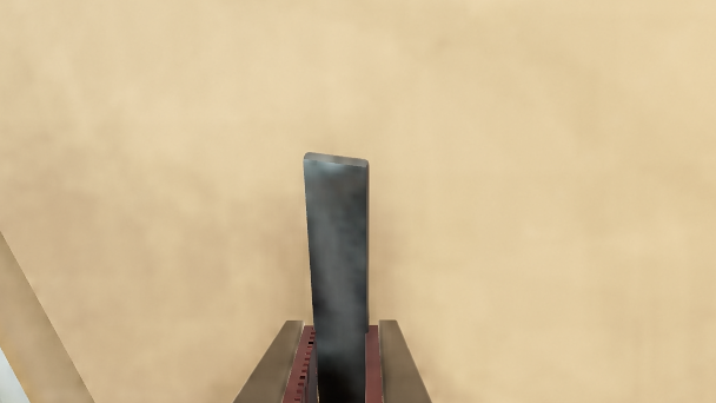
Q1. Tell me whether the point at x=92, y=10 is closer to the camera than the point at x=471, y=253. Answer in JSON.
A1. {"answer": true}

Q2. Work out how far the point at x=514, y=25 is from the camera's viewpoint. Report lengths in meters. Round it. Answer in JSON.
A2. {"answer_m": 0.20}

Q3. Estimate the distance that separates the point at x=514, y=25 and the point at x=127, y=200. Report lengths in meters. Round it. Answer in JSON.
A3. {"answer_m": 0.11}

